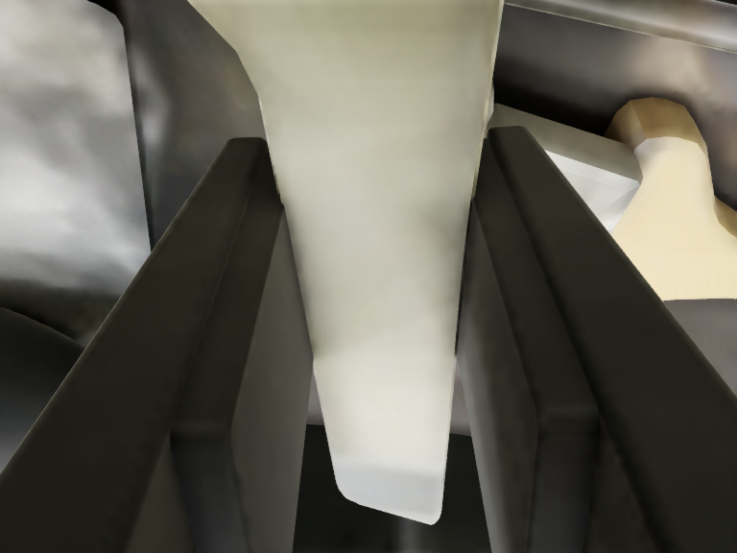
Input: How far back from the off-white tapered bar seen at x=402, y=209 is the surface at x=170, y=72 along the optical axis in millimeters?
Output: 75 mm
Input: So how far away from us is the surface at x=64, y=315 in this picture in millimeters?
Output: 183 mm
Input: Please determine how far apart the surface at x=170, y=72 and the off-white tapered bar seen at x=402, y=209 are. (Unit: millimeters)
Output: 91 mm
